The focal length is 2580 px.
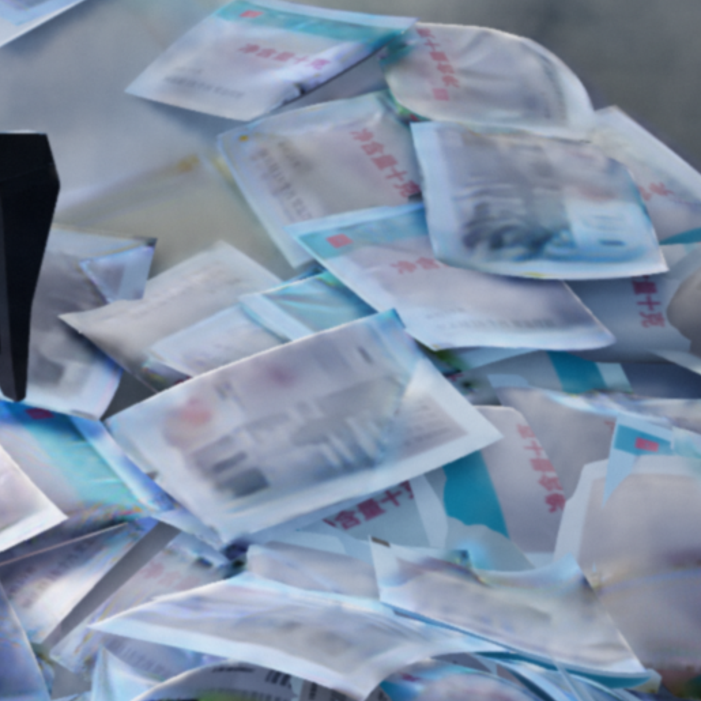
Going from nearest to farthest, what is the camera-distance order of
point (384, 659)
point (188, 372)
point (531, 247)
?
point (384, 659)
point (188, 372)
point (531, 247)

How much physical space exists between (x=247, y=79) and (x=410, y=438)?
23.7 cm

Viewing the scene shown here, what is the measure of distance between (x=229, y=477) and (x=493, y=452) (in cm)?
8.9

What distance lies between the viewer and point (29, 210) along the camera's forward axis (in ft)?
2.508

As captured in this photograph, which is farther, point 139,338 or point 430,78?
point 430,78

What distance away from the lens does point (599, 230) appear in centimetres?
94.5

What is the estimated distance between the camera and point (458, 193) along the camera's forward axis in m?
0.955

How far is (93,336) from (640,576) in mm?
215

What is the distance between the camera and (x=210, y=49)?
1.036 m

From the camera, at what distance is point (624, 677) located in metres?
0.750

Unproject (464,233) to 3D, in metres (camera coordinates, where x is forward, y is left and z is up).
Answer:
(0.938, -0.041, 0.042)

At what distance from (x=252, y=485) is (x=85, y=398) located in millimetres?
87

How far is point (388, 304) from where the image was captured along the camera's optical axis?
89.9 centimetres

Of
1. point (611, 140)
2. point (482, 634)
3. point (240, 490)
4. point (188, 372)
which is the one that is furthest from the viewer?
point (611, 140)

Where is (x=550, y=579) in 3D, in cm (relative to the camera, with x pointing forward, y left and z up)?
(79.7, -6.1, -7.0)

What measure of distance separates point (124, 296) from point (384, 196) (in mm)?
111

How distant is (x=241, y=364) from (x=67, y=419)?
0.062m

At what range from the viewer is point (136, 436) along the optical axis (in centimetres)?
84.2

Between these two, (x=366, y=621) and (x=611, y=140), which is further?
(x=611, y=140)

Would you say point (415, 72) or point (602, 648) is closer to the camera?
point (602, 648)

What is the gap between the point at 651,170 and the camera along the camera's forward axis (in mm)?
994

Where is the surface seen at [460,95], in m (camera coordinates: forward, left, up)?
(1.020, -0.044, 0.101)

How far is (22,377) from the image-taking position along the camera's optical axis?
79.4cm
